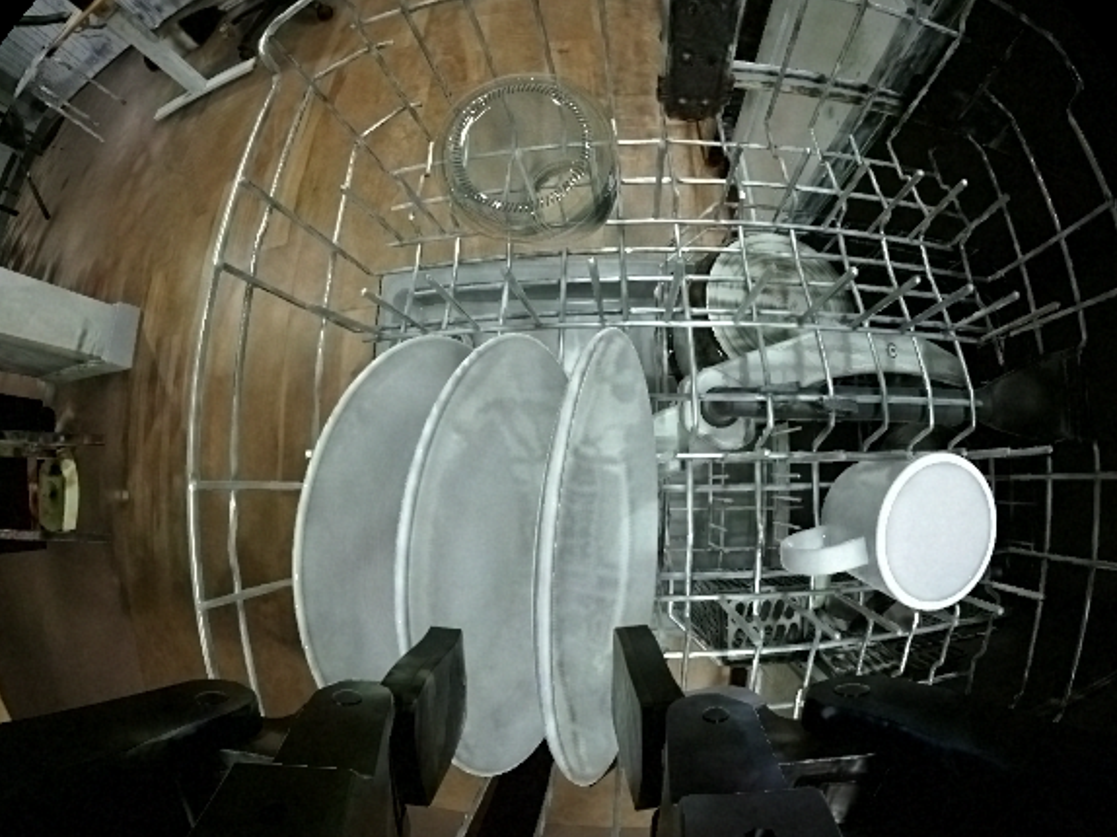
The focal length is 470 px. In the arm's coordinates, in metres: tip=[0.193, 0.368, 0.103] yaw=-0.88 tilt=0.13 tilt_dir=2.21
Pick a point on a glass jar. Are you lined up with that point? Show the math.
Glass jar: at (510, 181)
Where the gripper would land: (550, 643)
Offset right in the picture ≈ -0.018 m
Offset up in the picture ≈ 0.152 m
Picture right, in the arm's axes = (cos(yaw), sin(yaw)) = (cos(-0.88), sin(-0.88)) = (0.637, -0.771)
Picture up, in the arm's axes = (-sin(yaw), cos(yaw)) = (0.771, 0.637)
Move = offset right × picture right + offset up × picture up = -0.018 × (0.637, -0.771) + 0.152 × (0.771, 0.637) = (0.106, 0.111) m
Target = tip + move = (0.193, 0.368) + (0.106, 0.111) = (0.299, 0.479) m
Length of the move = √(0.106² + 0.111²) = 0.153 m
Lined up (within 0.02 m)? 0.153 ≥ 0.02, so no
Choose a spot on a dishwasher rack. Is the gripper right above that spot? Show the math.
Dishwasher rack: at (1022, 405)
Where the gripper would land: (550, 643)
Offset right in the picture ≈ 0.330 m
Offset up in the picture ≈ 0.085 m
Picture right, in the arm's axes = (cos(yaw), sin(yaw)) = (cos(-0.88), sin(-0.88)) = (0.637, -0.771)
Picture up, in the arm's axes = (-sin(yaw), cos(yaw)) = (0.771, 0.637)
Move = offset right × picture right + offset up × picture up = 0.330 × (0.637, -0.771) + 0.085 × (0.771, 0.637) = (0.276, -0.200) m
Target = tip + move = (0.193, 0.368) + (0.276, -0.200) = (0.469, 0.168) m
Length of the move = √(0.276² + (-0.200)²) = 0.341 m
Lined up (within 0.02 m)? 0.341 ≥ 0.02, so no
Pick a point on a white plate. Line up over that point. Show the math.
White plate: at (606, 396)
Where the gripper would land: (550, 643)
Offset right in the picture ≈ 0.014 m
Offset up in the picture ≈ 0.078 m
Picture right, in the arm's axes = (cos(yaw), sin(yaw)) = (cos(-0.88), sin(-0.88)) = (0.637, -0.771)
Picture up, in the arm's axes = (-sin(yaw), cos(yaw)) = (0.771, 0.637)
Move = offset right × picture right + offset up × picture up = 0.014 × (0.637, -0.771) + 0.078 × (0.771, 0.637) = (0.069, 0.039) m
Target = tip + move = (0.193, 0.368) + (0.069, 0.039) = (0.262, 0.407) m
Length of the move = √(0.069² + 0.039²) = 0.079 m
Lined up before the move (within 0.02 m)? 0.079 ≥ 0.02, so no
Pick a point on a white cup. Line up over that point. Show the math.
White cup: at (872, 532)
Where the gripper would land: (550, 643)
Offset right in the picture ≈ 0.149 m
Offset up in the picture ≈ 0.012 m
Picture right, in the arm's axes = (cos(yaw), sin(yaw)) = (cos(-0.88), sin(-0.88)) = (0.637, -0.771)
Picture up, in the arm's axes = (-sin(yaw), cos(yaw)) = (0.771, 0.637)
Move = offset right × picture right + offset up × picture up = 0.149 × (0.637, -0.771) + 0.012 × (0.771, 0.637) = (0.104, -0.107) m
Target = tip + move = (0.193, 0.368) + (0.104, -0.107) = (0.297, 0.261) m
Length of the move = √(0.104² + (-0.107)²) = 0.149 m
Lined up before the move (within 0.02 m)? 0.149 ≥ 0.02, so no
